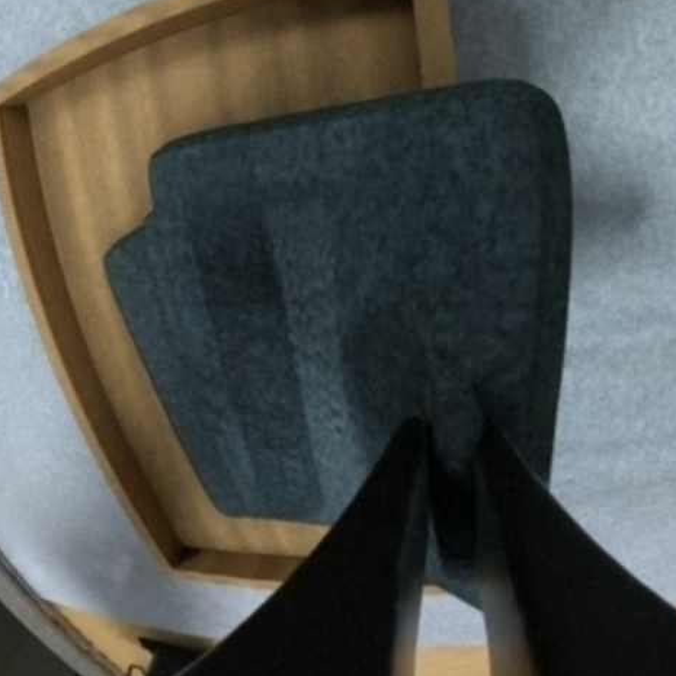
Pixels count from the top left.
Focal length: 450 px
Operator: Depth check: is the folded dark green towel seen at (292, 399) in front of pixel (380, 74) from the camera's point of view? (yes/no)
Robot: no
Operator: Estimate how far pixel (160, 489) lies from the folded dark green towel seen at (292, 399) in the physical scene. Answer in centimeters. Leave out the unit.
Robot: 10.8
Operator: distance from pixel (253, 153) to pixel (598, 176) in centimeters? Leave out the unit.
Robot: 10.5
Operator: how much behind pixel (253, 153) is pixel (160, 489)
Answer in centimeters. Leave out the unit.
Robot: 9.2
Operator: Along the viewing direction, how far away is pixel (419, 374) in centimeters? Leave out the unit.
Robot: 8.1
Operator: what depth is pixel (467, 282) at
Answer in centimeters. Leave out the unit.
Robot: 7.5
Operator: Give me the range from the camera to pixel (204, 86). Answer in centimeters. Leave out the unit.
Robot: 12.2
